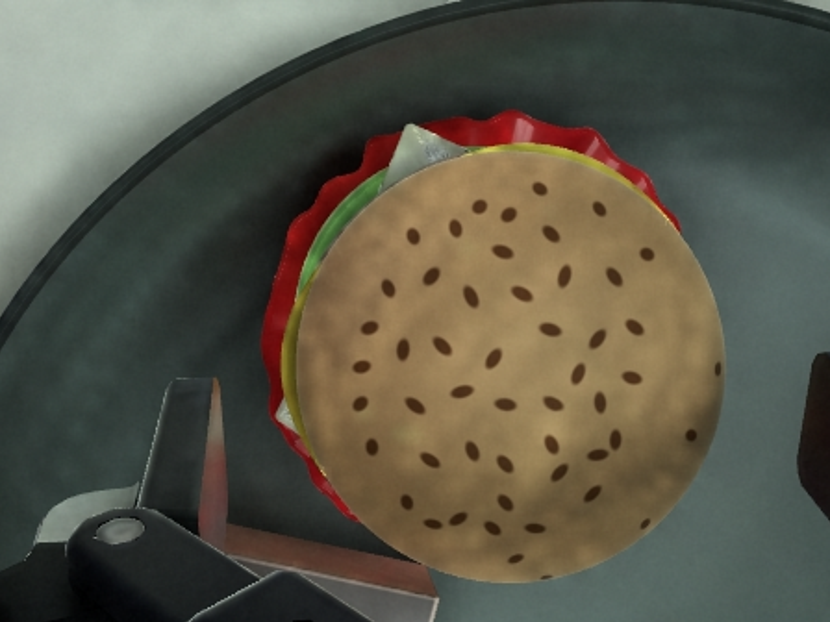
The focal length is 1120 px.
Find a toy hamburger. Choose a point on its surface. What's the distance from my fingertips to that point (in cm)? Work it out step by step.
Where the fingertips would meet: at (496, 383), depth ≈ 17.5 cm
Toy hamburger: at (588, 345), depth ≈ 15.3 cm
Forward = object depth - fingertip depth = 15.3 - 17.5 = -2.2 cm
Right of the fingertips ≈ 0.9 cm
Down from the fingertips ≈ -0.6 cm
Distance = √(forward² + right² + down²) = √((-2.2)² + 0.9² + (-0.6)²) = 2.5 cm
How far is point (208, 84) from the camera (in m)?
0.220
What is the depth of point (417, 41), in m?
0.186
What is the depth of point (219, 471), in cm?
15.5
